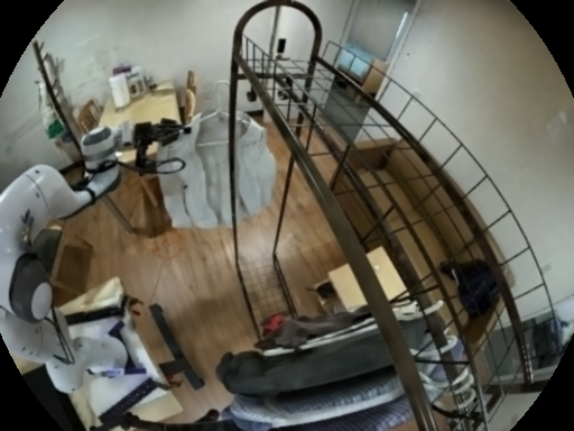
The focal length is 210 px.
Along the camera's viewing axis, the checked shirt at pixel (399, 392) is 22.0 cm out.
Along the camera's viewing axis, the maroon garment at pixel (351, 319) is 48.8 cm out.
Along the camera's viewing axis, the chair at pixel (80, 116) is 114.1 cm out.
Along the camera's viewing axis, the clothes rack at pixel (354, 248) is 16.0 cm out.
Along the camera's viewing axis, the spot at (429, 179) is 160.0 cm out.
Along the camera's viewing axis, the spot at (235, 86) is 46.1 cm out.
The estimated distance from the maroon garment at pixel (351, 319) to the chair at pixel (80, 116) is 246.6 cm.
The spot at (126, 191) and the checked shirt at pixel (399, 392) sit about 251.3 cm from each other.
